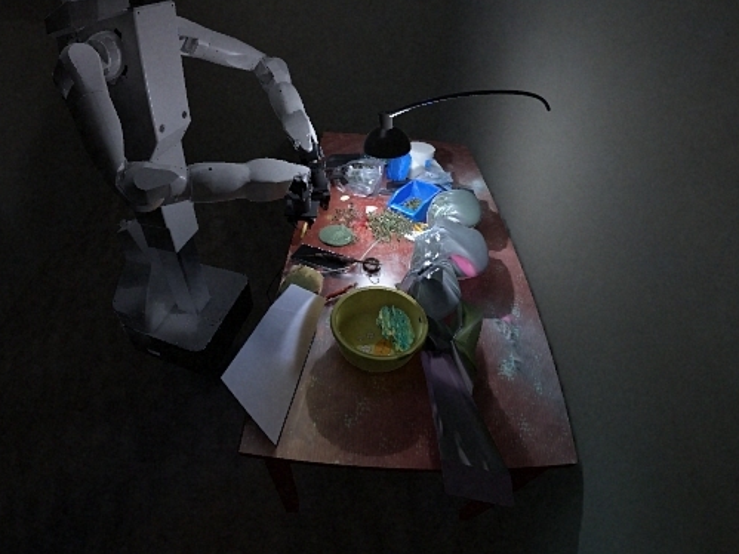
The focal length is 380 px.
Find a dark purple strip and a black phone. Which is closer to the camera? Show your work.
Dark purple strip: at (456, 428), depth ≈ 70.7 cm
Black phone: at (305, 248), depth ≈ 118.1 cm
Depths: 70.7 < 118.1
Closer to the camera: dark purple strip
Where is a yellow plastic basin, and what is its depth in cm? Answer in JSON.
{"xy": [356, 335], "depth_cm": 95.0}
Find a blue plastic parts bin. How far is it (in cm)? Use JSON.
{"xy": [397, 196], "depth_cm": 133.7}
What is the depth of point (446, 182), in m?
1.318
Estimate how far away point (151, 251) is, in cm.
154.6
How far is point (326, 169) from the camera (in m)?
1.545
